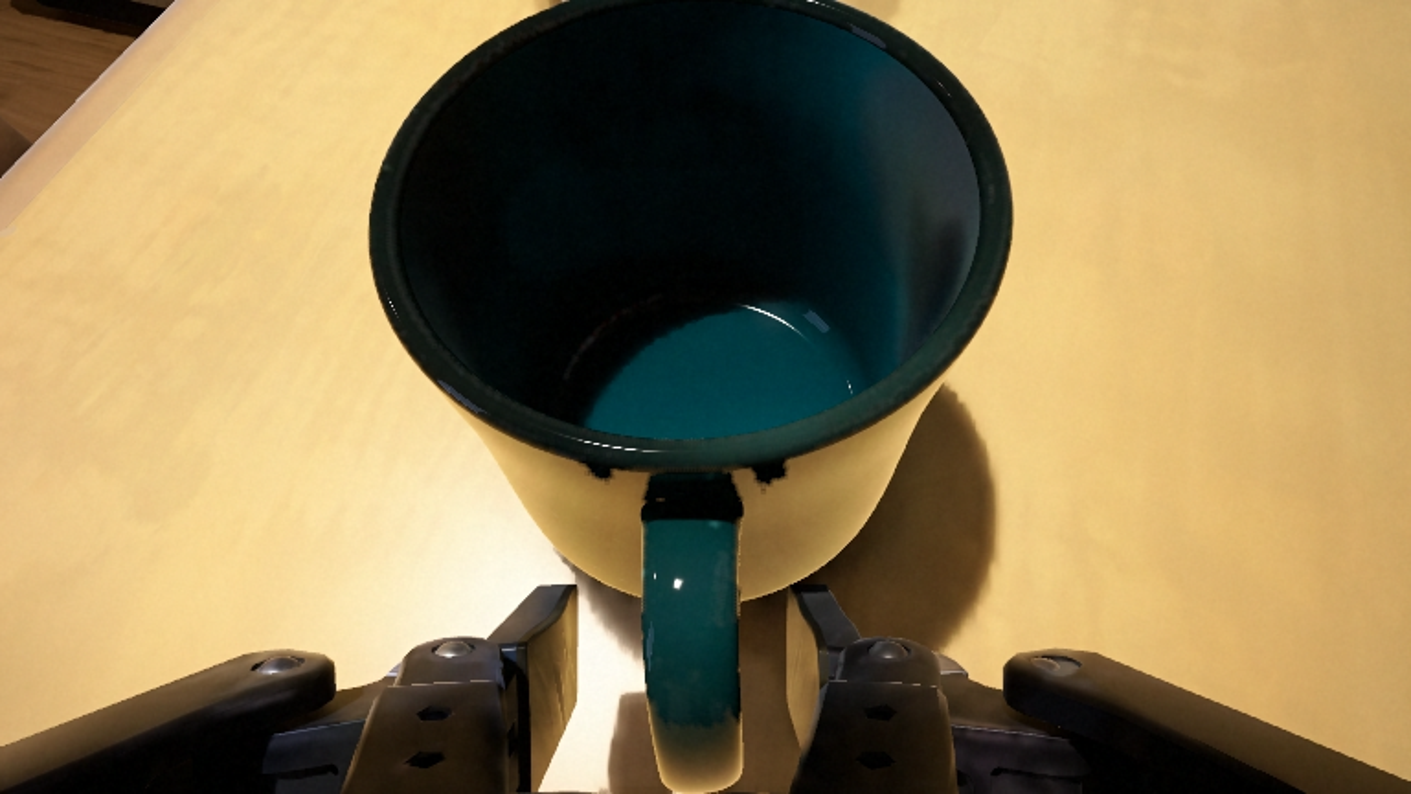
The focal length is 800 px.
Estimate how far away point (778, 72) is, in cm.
16.5
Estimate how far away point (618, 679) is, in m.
0.182
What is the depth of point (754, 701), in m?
0.180
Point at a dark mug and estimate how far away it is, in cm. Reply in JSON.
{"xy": [796, 212], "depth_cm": 19.3}
